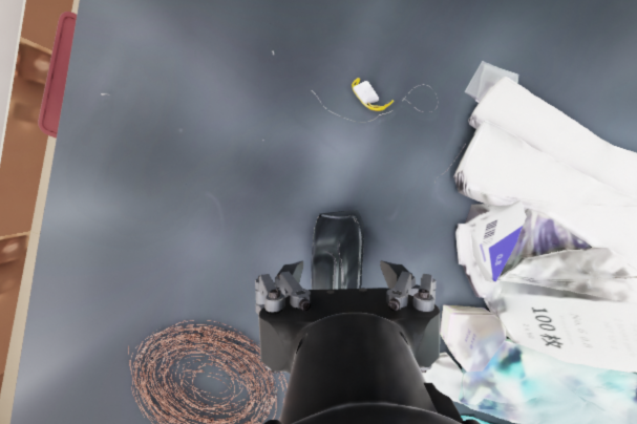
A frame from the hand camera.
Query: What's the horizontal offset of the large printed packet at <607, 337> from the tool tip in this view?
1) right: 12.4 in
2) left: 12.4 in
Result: 1
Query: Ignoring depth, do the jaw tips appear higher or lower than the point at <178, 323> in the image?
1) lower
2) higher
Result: 2
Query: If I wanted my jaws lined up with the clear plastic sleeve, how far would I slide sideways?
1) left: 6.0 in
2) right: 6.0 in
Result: 2
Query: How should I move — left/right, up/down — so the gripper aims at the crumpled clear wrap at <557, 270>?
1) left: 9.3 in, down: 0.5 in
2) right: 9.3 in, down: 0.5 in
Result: 2
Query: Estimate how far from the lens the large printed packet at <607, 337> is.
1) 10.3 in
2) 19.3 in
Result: 1
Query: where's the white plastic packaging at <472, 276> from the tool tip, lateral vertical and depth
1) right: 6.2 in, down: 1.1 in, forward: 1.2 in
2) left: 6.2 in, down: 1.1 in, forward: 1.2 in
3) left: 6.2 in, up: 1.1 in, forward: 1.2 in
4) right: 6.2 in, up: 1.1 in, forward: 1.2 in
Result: 1
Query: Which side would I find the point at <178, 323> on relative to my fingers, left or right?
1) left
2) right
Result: 1
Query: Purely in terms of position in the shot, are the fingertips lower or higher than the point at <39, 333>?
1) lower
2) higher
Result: 2
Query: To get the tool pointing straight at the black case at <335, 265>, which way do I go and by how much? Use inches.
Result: left: 0.3 in, down: 0.3 in
